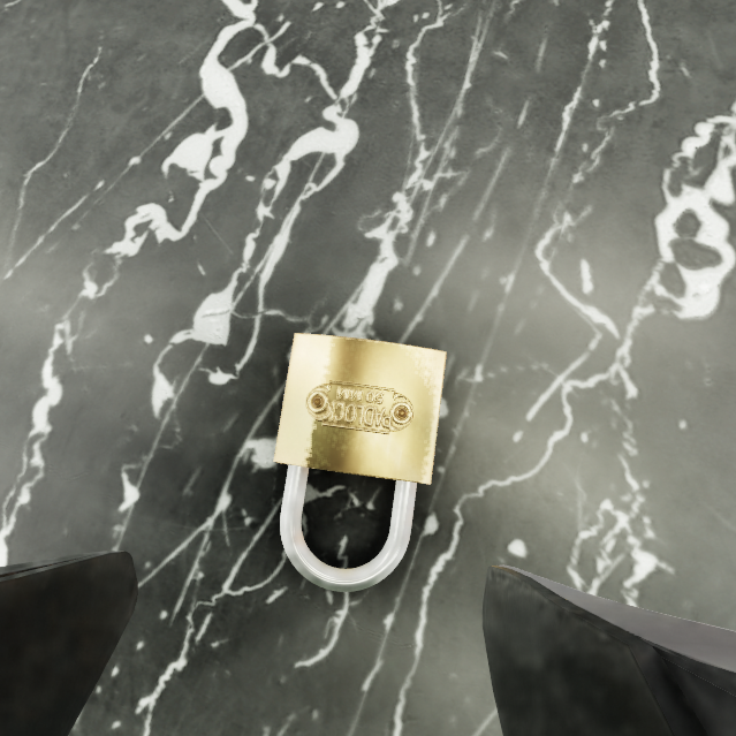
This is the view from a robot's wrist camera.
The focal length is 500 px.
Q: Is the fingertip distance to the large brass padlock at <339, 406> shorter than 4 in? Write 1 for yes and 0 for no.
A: 1
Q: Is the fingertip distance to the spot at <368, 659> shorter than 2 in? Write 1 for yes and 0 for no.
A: 0
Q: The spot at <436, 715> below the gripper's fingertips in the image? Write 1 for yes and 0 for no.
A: 1
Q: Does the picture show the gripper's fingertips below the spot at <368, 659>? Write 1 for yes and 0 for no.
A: 0
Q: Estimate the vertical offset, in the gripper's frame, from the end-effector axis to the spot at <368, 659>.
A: 2.8 in down
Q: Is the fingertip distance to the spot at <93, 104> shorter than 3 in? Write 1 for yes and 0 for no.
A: 0
